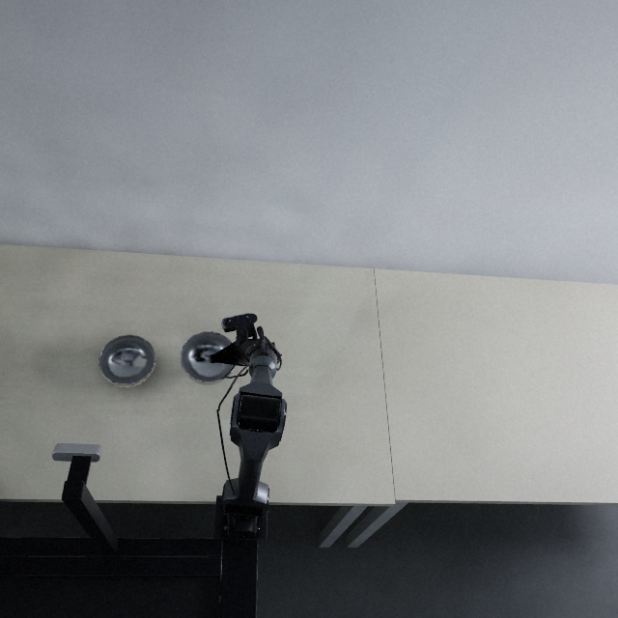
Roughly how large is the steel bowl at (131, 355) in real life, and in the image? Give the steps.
Physical size ~ 13.7 cm
Edges: (98, 361), (155, 361)
Size in pixels = 155 - 98 = 57 px
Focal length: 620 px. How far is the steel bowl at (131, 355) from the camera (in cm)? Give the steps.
Distance = focal length * physical size / size in pixels = 620 * 13.7 / 57 = 149.0 cm
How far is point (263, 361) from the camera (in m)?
1.267
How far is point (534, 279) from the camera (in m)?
1.958
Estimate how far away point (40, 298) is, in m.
1.673
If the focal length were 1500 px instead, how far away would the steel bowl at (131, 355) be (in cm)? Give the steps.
Distance = focal length * physical size / size in pixels = 1500 * 13.7 / 57 = 360.5 cm
